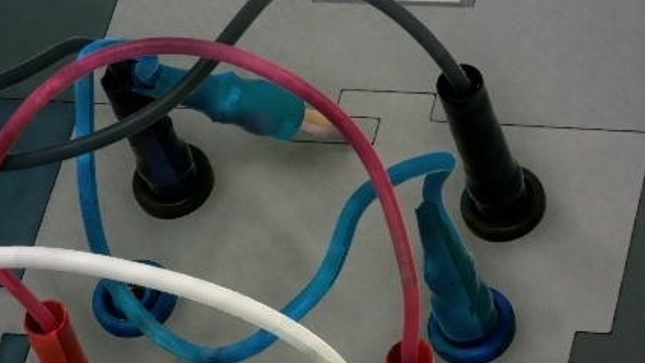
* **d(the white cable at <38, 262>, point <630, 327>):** 114 millimeters.
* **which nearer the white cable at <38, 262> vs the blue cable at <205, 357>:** The white cable.
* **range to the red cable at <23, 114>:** 429 millimeters.
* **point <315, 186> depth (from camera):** 502 millimeters.
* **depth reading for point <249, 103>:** 489 millimeters.
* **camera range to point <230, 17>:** 528 millimeters.
